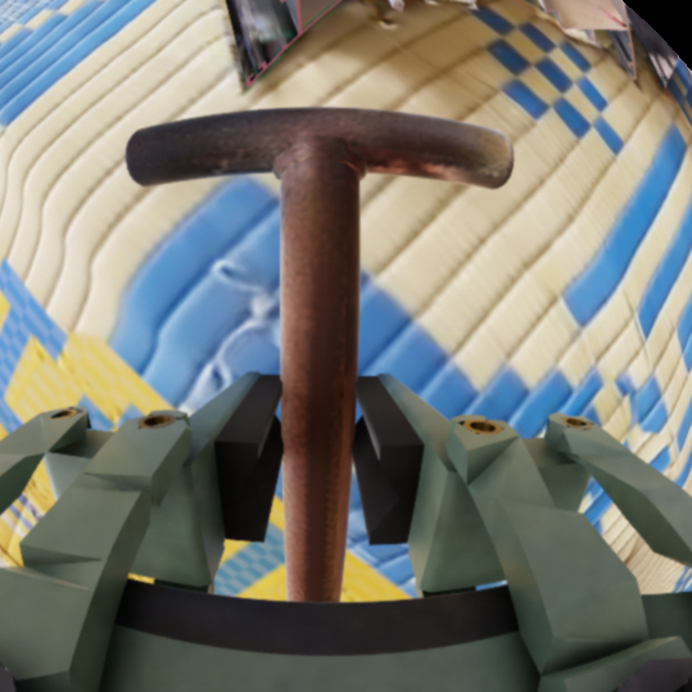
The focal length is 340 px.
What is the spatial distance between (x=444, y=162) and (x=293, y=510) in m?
0.110

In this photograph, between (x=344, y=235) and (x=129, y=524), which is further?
(x=344, y=235)

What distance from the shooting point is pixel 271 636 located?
1.7 centimetres

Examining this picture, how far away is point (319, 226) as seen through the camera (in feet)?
0.264

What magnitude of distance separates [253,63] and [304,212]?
75mm

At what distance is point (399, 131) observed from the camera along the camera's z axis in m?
0.079

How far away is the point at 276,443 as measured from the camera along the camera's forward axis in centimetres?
8.9

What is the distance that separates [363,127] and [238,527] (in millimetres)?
97

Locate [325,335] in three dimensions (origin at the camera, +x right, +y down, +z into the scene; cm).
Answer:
(-0.5, -0.3, 8.5)

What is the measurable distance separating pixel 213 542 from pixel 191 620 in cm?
3.5

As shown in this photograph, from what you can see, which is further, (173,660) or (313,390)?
(313,390)

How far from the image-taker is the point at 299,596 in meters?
0.098

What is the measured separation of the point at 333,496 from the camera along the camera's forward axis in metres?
0.092

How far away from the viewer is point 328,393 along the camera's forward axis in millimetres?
87

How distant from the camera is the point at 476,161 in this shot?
8.3 cm

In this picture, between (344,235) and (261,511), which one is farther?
(344,235)

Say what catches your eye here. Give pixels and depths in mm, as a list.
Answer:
- brown hammer (357, 144): 81 mm

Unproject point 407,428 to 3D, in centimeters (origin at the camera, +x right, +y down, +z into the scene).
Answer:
(1.2, 1.5, 6.2)
